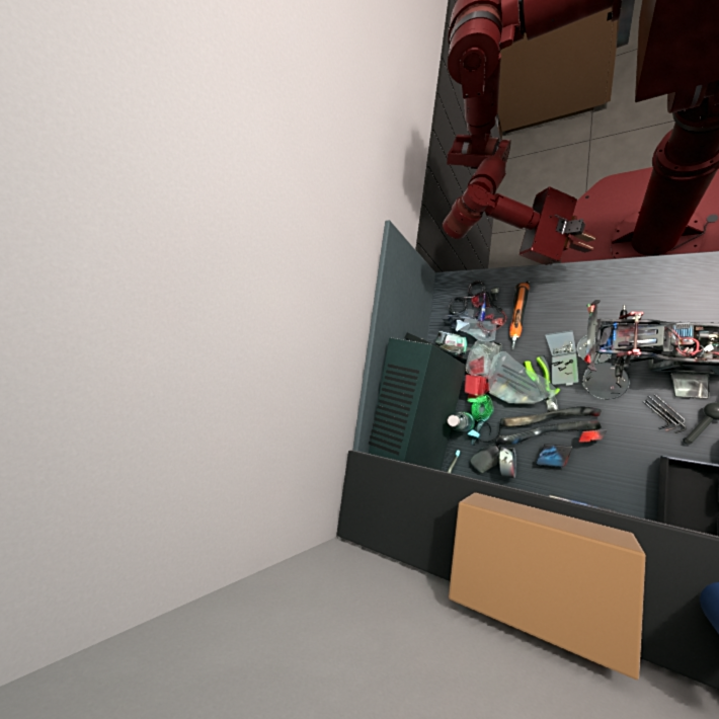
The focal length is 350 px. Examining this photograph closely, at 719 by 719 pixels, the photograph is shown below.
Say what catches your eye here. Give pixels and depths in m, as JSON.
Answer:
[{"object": "translucent plastic bags", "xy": [516, 382], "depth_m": 0.903}, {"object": "small clear box", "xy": [689, 386], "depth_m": 0.760}, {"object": "rc crawler chassis", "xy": [631, 335], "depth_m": 0.699}]

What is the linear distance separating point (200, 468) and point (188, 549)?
0.349ft

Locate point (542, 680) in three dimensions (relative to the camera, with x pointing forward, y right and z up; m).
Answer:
(0.423, 0.219, -0.385)

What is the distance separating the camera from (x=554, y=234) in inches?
30.12

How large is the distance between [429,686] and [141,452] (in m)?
0.42

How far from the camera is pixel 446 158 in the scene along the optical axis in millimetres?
1169

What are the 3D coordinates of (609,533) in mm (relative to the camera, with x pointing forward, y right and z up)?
(482, 339, -236)

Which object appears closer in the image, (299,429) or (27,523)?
(27,523)

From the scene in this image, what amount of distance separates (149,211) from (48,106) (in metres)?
0.11

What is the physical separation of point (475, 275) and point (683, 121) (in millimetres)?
510

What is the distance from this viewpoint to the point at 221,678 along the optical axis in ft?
1.16

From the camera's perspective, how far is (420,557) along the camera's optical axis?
2.114ft

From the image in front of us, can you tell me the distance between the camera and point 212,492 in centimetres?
48.5

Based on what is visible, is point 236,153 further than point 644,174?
No

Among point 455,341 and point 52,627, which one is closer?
point 52,627

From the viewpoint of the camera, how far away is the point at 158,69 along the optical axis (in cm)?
39.4

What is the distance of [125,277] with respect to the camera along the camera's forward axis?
0.38m

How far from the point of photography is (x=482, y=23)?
22.31 inches
